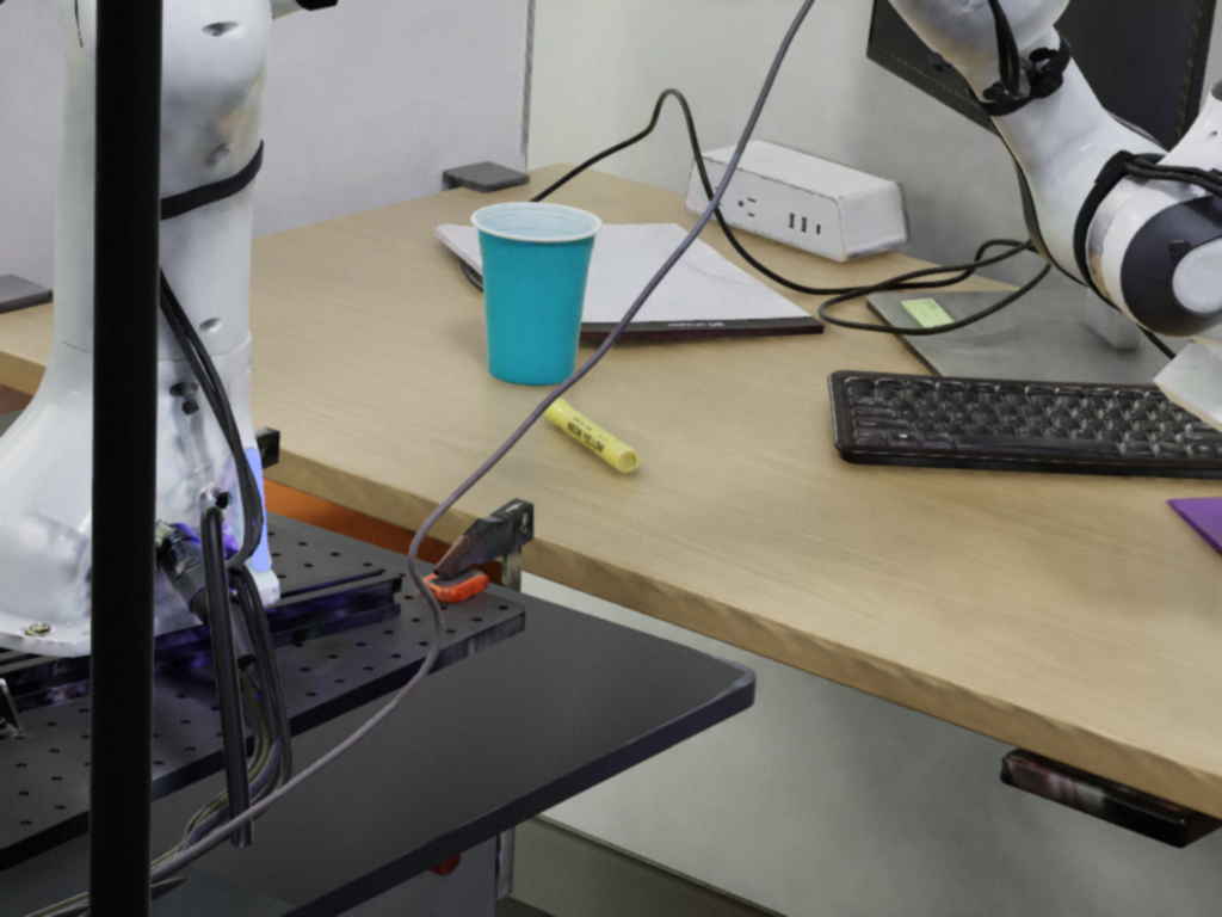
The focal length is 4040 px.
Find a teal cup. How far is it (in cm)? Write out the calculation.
Location: (559, 253)
Edges: (537, 202), (537, 385)
Size in the image = 385 - 202 = 183 px
True size ~ 14.1 cm
Distance = focal length * true size / size in the image = 4040 * 14.1 / 183 = 311.3 cm
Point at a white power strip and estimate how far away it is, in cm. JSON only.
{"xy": [775, 196], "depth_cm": 333.7}
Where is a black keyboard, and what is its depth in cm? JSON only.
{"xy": [1026, 441], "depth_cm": 284.2}
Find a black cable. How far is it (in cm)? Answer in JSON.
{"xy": [853, 293], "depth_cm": 321.5}
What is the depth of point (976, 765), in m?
3.51
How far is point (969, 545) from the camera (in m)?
2.69
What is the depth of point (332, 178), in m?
3.40
